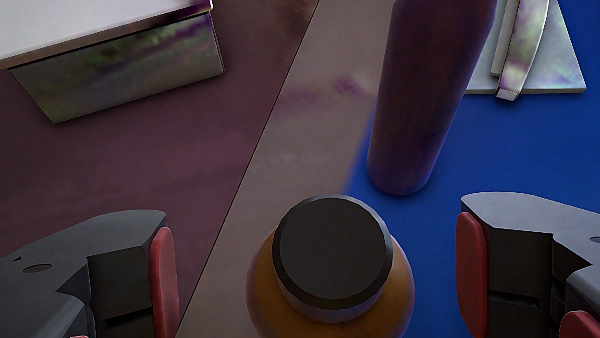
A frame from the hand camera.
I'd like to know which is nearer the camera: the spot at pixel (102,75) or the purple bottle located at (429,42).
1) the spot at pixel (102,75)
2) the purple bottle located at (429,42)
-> 2) the purple bottle located at (429,42)
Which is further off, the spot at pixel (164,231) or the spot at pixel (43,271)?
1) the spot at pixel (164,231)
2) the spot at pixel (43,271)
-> 1) the spot at pixel (164,231)
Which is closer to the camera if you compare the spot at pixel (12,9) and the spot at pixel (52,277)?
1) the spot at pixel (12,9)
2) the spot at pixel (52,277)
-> 2) the spot at pixel (52,277)
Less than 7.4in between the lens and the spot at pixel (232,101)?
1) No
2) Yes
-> 1) No
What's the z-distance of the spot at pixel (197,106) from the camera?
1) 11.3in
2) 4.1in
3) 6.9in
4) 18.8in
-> 1) 11.3in
